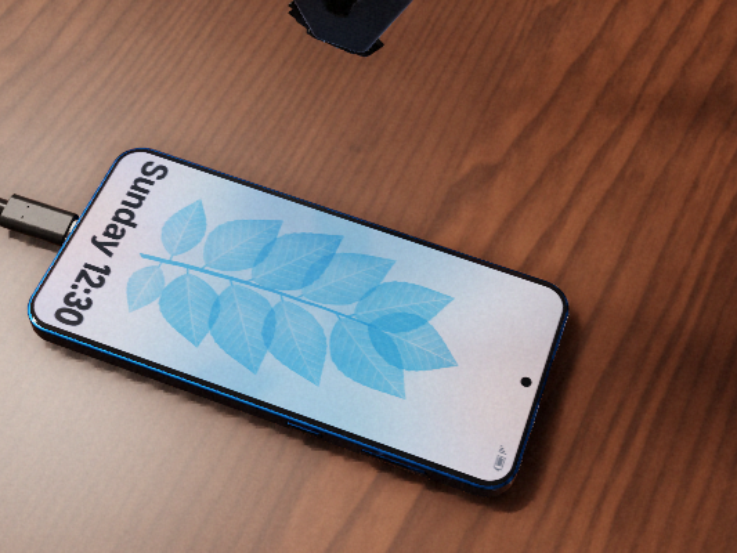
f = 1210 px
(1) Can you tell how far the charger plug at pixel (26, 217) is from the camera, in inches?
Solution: 15.4 in
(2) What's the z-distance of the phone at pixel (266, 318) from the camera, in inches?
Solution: 14.8 in
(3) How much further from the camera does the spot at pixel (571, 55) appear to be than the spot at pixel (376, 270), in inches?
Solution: 2.4 in
